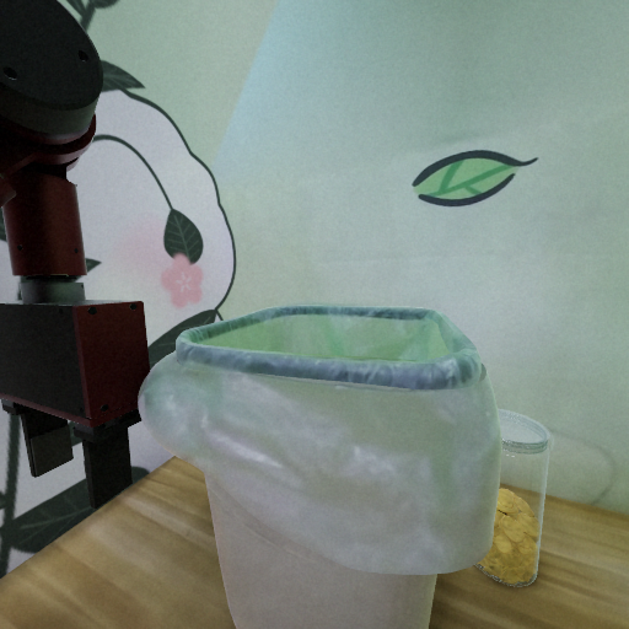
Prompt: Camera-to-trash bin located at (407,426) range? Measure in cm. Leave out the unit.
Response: 13.1

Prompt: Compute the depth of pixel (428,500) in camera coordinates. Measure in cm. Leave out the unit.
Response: 12.4

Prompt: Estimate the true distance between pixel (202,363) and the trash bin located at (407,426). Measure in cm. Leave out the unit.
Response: 12.9

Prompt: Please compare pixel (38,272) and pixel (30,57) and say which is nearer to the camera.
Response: pixel (30,57)

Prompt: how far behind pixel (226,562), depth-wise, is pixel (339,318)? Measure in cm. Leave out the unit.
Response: 14.0

